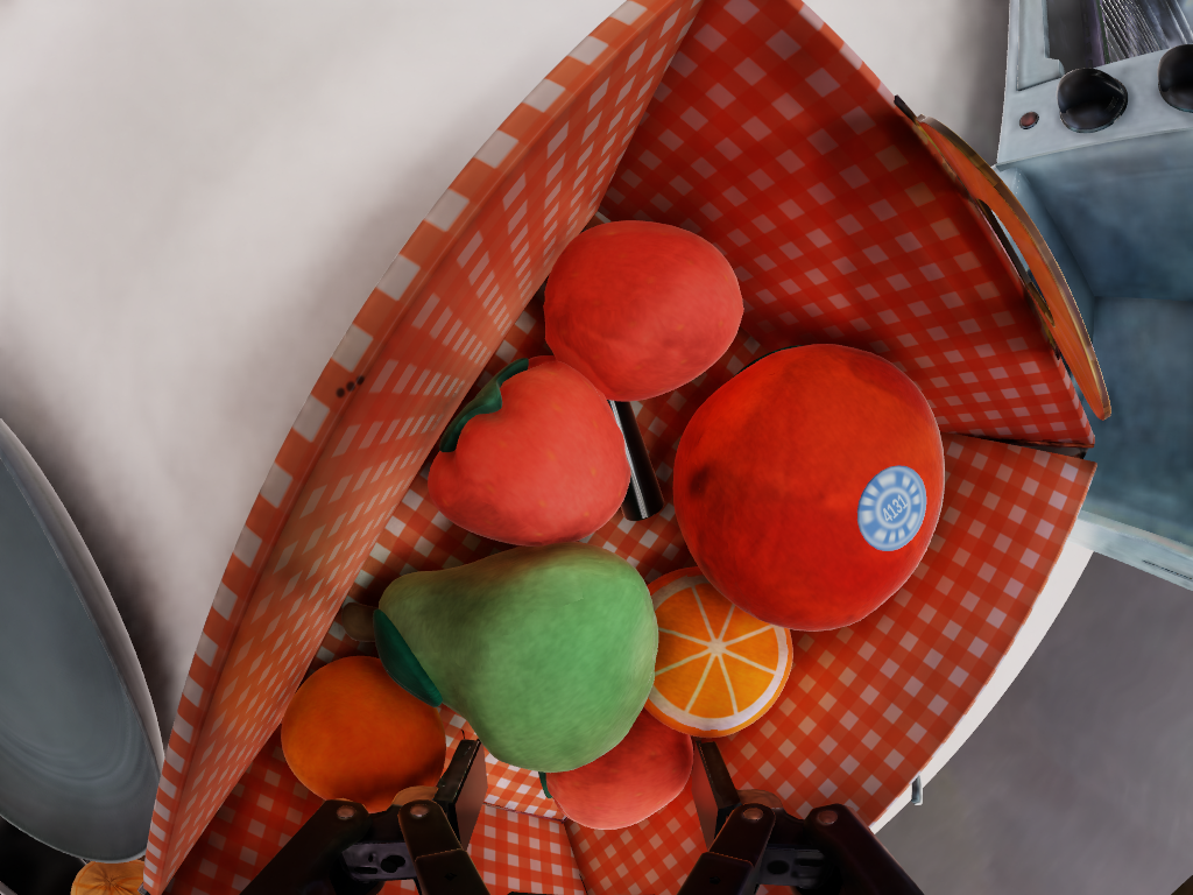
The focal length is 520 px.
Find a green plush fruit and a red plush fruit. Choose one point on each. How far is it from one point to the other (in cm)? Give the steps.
Green plush fruit: pixel (478, 636), depth ≈ 11.1 cm
Red plush fruit: pixel (510, 484), depth ≈ 11.2 cm
Offset across the image ≈ 3.6 cm
Depth offset = 11.2 - 11.1 = 0.1 cm
Distance = √(offset across the image² + depth offset²) = √(3.6² + 0.1²) = 3.6 cm
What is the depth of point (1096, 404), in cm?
7.4
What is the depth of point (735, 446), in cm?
12.1
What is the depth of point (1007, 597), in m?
0.12
